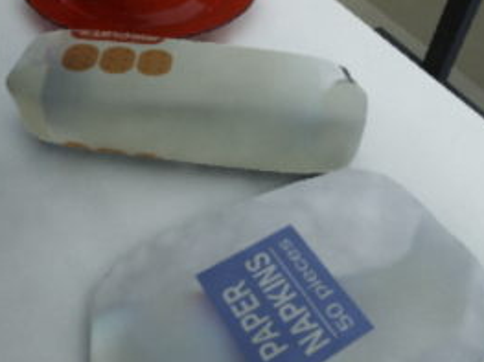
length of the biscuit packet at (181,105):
271 mm
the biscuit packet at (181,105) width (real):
98 mm
